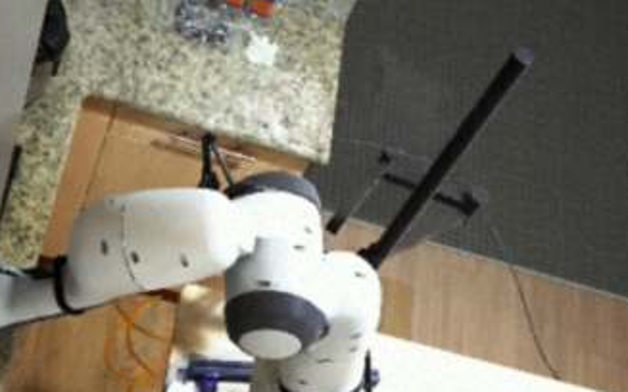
Along the depth axis, the spot at pixel 116,362 lies beyond the spot at pixel 267,277 by 1.97 m.
Measured point to point, the spot at pixel 423,239 and the spot at pixel 267,277 are 0.74 m apart.
Between the spot at pixel 173,2 and the spot at pixel 423,239, the lens is nearest to the spot at pixel 423,239.
The distance of the spot at pixel 116,362 from the spot at pixel 64,202 is about 0.49 m.
Of the spot at pixel 66,127 and the spot at pixel 327,25, the camera is farther from the spot at pixel 327,25.
